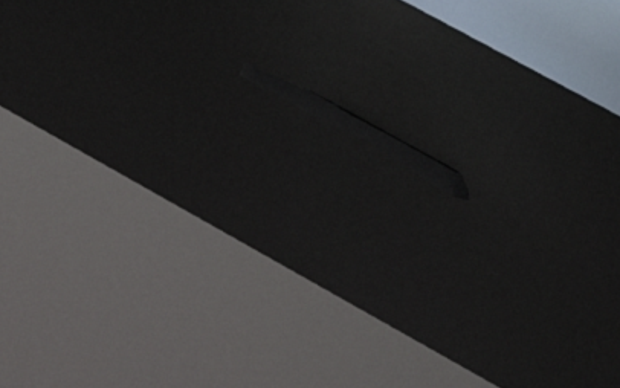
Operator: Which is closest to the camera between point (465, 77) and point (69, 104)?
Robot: point (465, 77)
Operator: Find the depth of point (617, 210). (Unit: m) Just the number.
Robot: 3.21
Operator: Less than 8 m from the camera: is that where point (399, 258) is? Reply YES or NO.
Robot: YES
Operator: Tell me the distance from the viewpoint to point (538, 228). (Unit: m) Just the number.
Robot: 3.34
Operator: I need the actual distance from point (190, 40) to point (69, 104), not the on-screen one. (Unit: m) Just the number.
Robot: 0.37
